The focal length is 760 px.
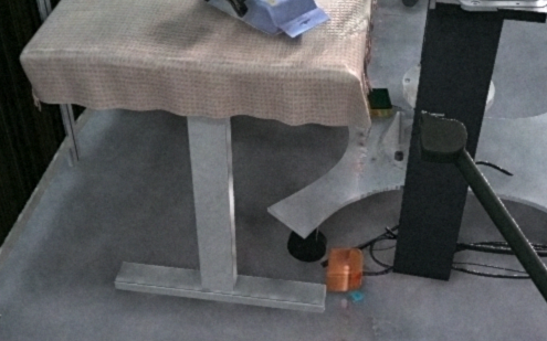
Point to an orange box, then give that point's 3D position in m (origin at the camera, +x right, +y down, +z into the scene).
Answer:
(345, 262), at (0.177, 0.226, 1.884)

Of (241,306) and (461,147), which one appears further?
(241,306)

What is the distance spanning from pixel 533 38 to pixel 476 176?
1.728m

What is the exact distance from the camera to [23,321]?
1816 millimetres

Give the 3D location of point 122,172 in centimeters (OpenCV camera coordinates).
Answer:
(-44.9, 0.6, 223.8)

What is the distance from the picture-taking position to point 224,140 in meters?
1.549

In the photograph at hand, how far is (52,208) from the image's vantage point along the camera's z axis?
2.121 metres

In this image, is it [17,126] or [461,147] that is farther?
[17,126]

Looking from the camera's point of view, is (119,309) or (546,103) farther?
(546,103)

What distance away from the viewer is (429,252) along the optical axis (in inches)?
73.41

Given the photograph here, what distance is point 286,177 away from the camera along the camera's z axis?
7.294ft

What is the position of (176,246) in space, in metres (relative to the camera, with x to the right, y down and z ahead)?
(-0.257, 0.201, 2.007)

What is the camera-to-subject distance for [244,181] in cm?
220.8

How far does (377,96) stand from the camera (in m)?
2.199

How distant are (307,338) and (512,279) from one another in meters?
0.549

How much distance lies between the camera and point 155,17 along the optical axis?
4.689ft

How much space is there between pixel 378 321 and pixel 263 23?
819 mm

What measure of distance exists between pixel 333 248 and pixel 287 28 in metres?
0.740
